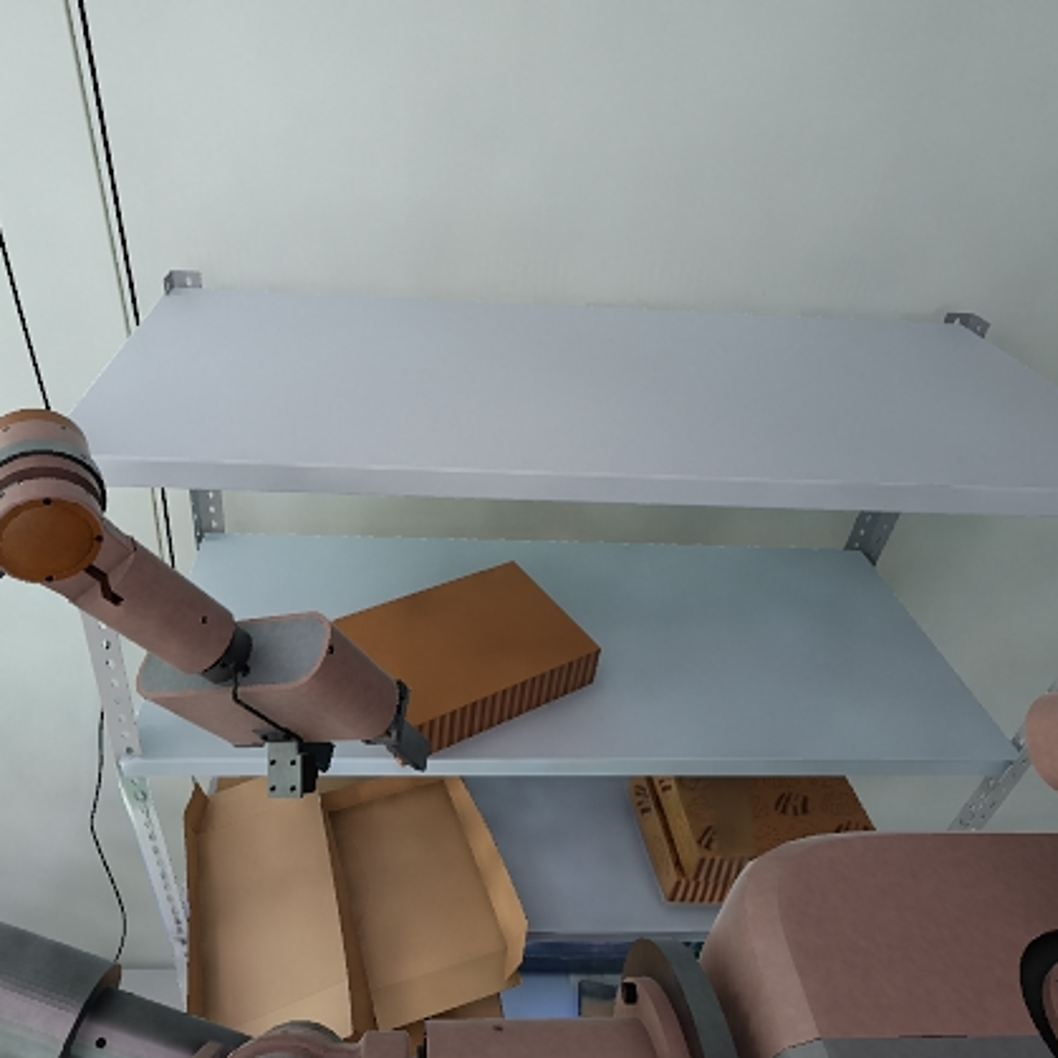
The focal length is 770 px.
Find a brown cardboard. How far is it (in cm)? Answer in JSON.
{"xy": [357, 872], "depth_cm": 107.1}
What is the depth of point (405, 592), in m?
1.047
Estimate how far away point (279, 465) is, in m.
0.616
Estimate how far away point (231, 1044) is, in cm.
42.8
